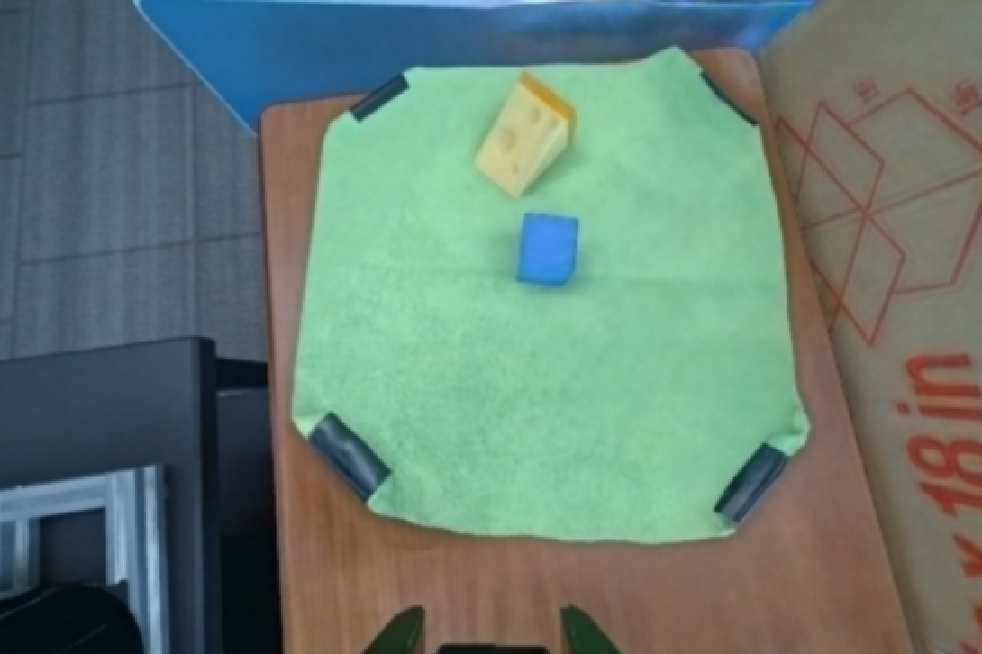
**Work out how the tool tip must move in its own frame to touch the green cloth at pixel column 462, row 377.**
17 mm left, 100 mm up, 52 mm forward

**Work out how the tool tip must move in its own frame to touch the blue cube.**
31 mm right, 159 mm up, 24 mm forward

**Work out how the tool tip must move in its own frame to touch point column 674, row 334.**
108 mm right, 125 mm up, 51 mm forward

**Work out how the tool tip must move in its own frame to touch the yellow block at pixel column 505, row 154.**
9 mm right, 233 mm up, 42 mm forward

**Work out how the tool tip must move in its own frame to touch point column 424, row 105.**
43 mm left, 276 mm up, 54 mm forward

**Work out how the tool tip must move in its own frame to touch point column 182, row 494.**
219 mm left, 18 mm up, 106 mm forward

